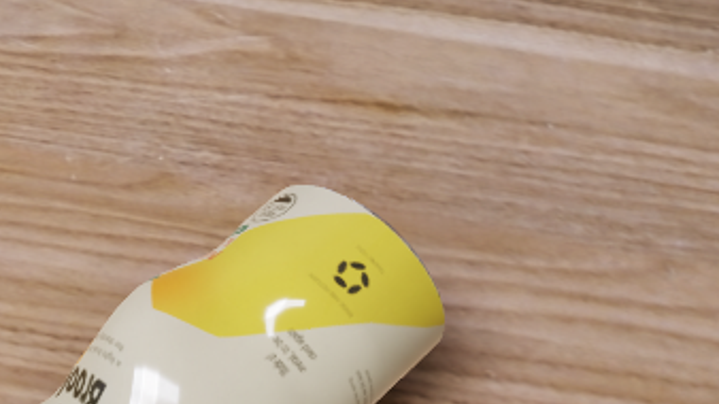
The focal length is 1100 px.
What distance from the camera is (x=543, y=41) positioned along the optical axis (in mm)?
444

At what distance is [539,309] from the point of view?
381mm

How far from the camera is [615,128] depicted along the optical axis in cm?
42.5

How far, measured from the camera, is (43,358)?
1.134ft

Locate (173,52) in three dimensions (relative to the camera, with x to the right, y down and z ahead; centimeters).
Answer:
(-7.1, -5.7, 41.9)

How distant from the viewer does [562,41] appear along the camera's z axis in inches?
17.52

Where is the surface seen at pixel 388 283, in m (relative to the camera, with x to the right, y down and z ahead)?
(0.007, 0.023, 0.306)

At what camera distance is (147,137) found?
1.303ft

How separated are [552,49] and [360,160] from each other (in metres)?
0.092

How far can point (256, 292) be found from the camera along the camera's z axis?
0.977 ft

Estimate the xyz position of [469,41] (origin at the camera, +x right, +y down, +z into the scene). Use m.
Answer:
(0.040, -0.061, 0.439)

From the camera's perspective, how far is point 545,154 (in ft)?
1.363

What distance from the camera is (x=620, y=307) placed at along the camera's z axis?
1.264ft
